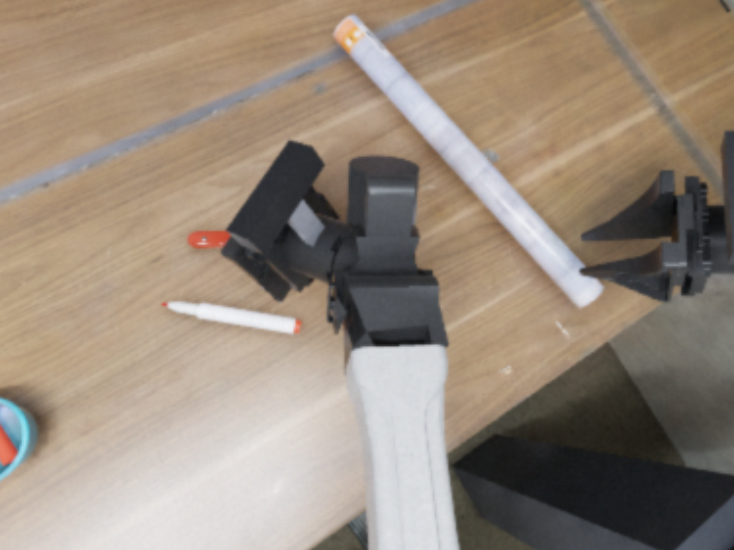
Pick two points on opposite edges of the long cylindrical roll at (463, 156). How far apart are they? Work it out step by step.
True size ~ 44.5 cm
Opposite edges: (341, 21), (592, 299)
Size in the image = sqrt((592 - 341)**2 + (299 - 21)**2) = 375 px
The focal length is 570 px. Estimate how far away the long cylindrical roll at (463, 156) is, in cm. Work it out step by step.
Distance from the camera = focal length * true size / size in the image = 570 * 44.5 / 375 = 67.6 cm
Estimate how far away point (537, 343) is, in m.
0.660
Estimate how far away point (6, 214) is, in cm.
58.9
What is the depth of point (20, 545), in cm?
51.0
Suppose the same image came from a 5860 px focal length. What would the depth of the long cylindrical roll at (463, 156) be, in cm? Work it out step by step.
Distance from the camera = focal length * true size / size in the image = 5860 * 44.5 / 375 = 695.4 cm
